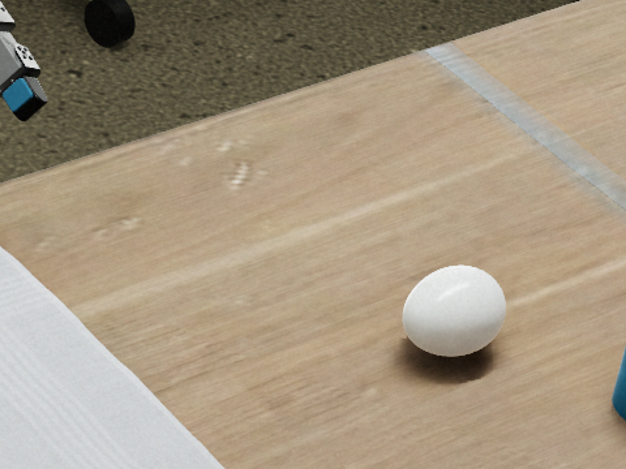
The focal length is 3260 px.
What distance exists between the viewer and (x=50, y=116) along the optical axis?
11.418 ft

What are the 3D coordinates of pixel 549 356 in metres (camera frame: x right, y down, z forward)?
(0.125, 0.064, 1.722)

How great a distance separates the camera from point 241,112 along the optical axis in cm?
186.5

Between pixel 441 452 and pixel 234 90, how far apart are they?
77.16 inches

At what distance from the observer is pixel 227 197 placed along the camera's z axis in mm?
1794

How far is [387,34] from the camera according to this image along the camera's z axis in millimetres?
3723

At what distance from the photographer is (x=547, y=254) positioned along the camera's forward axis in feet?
5.898

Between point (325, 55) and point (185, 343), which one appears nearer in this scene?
point (185, 343)

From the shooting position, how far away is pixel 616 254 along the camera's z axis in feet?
5.932

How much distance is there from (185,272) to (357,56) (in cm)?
195.8

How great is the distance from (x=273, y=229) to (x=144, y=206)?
0.234ft

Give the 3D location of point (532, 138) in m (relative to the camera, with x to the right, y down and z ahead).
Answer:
(0.128, -0.056, 1.891)

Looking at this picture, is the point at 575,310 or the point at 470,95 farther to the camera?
the point at 470,95

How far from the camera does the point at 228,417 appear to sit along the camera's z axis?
1.638 meters

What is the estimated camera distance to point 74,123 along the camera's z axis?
347.7 cm

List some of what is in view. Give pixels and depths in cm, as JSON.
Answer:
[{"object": "white ball", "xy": [438, 309], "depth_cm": 167.4}]

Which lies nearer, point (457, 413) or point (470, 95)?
point (457, 413)

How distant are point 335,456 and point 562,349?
0.545 ft
